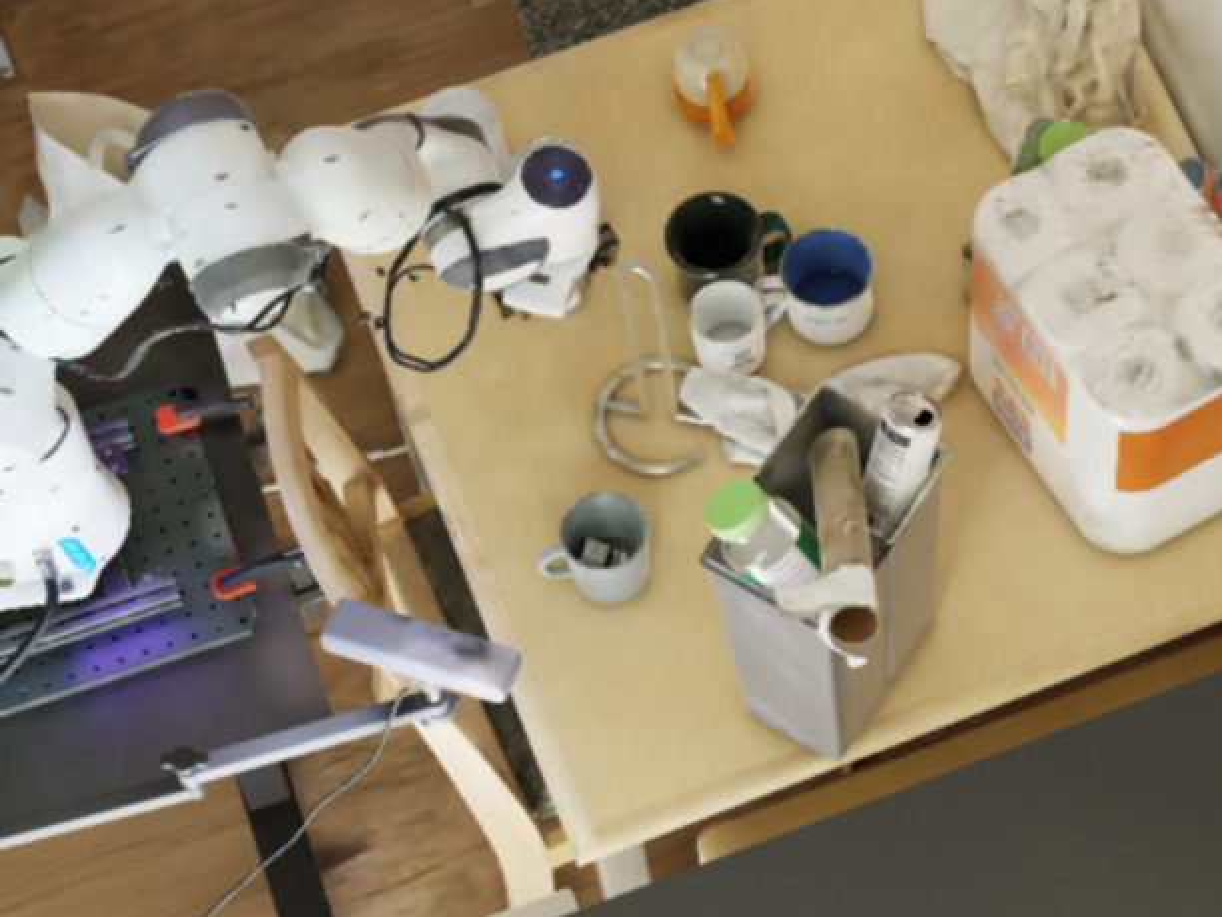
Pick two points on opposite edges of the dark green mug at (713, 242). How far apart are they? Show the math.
Physical span ≈ 13.5 cm
Edges: (669, 256), (788, 221)
Span in the image = √((788 − 669)² + (256 − 221)²) = 124 px
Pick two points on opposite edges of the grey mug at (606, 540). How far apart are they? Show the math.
Physical span ≈ 10.8 cm
Edges: (581, 590), (628, 498)
Span in the image = √((628 − 581)² + (590 − 498)²) = 103 px
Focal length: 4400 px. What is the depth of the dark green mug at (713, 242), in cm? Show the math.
Depth = focal length × physical span ÷ span in the image = 4400 × 13.5 ÷ 124 = 479.0 cm
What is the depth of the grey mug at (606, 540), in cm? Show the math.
Depth = focal length × physical span ÷ span in the image = 4400 × 10.8 ÷ 103 = 461.4 cm
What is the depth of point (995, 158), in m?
4.743
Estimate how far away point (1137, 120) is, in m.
4.728
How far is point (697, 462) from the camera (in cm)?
455.9
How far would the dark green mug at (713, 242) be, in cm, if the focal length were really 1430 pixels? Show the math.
Depth = focal length × physical span ÷ span in the image = 1430 × 13.5 ÷ 124 = 155.7 cm
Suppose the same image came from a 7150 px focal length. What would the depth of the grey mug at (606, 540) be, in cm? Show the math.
Depth = focal length × physical span ÷ span in the image = 7150 × 10.8 ÷ 103 = 749.7 cm
